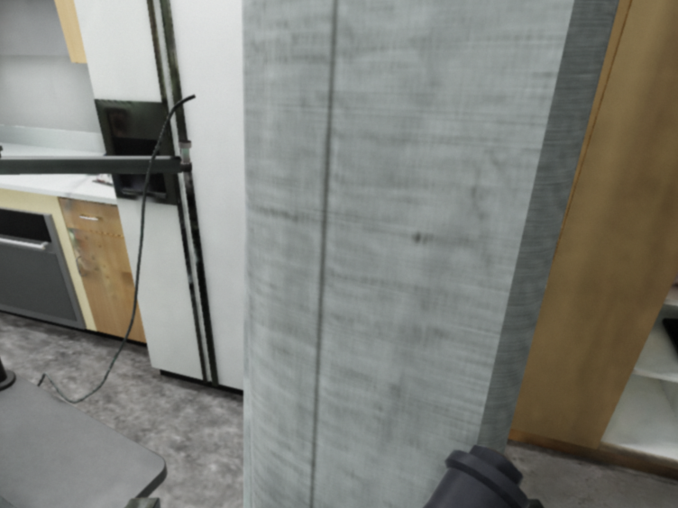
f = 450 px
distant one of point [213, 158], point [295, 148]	point [213, 158]
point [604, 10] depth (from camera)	25.3 cm
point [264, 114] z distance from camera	9.3 cm
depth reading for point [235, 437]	185.2 cm
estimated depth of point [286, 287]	10.1 cm
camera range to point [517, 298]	31.0 cm
